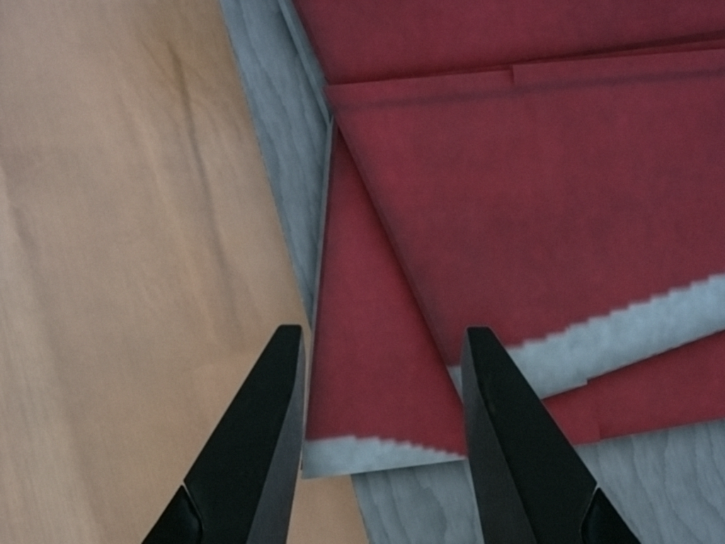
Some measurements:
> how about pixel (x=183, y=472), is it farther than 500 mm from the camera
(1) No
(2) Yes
1
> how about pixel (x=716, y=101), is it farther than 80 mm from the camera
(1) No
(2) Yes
2
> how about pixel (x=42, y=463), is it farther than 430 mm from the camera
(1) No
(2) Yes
1
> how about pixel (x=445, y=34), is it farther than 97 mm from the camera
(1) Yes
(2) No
1
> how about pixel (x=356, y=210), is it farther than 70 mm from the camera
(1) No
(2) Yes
2
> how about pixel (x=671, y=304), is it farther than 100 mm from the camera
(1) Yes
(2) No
1
